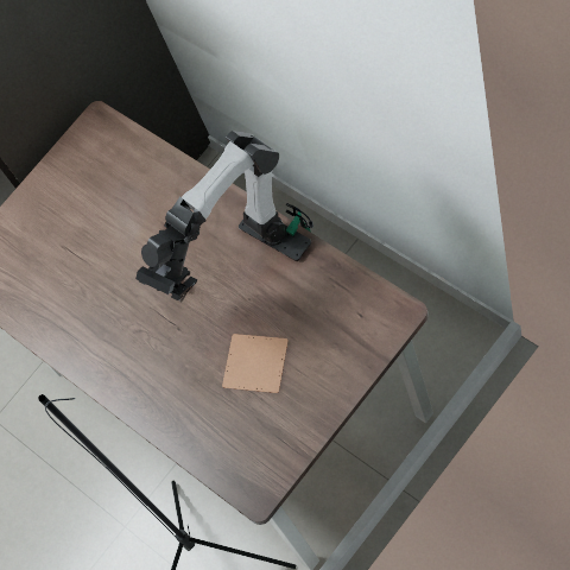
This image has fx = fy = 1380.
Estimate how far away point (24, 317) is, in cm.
376.7
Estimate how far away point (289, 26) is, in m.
3.443
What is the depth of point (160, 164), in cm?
386.0
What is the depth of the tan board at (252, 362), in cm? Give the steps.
True span ≈ 15.1 cm
Edges: (226, 360), (283, 366)
Span in the image = √((283 − 226)² + (366 − 360)²) = 57 px
Depth = focal length × true span / span in the image = 1380 × 15.1 / 57 = 365.6 cm
